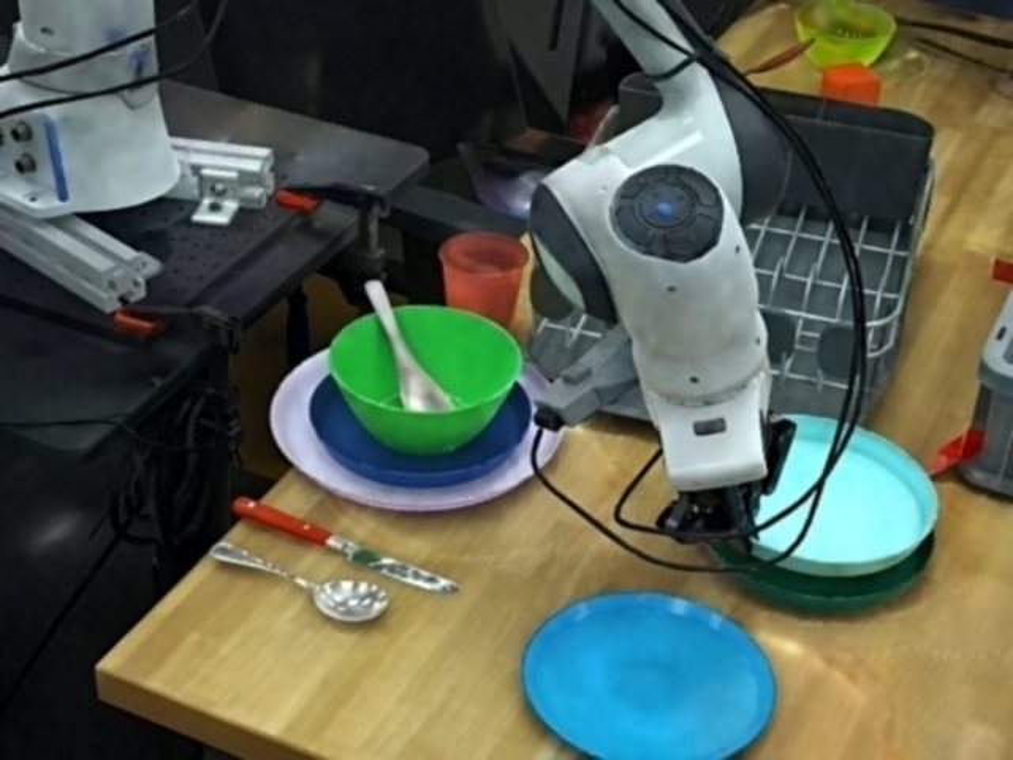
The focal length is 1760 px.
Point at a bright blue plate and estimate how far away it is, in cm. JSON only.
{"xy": [622, 706], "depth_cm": 121.7}
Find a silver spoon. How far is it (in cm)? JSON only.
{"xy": [339, 607], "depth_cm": 129.8}
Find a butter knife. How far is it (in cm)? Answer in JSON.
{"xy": [401, 569], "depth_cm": 133.3}
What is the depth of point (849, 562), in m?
1.287
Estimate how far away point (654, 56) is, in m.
1.148
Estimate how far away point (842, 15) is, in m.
2.175
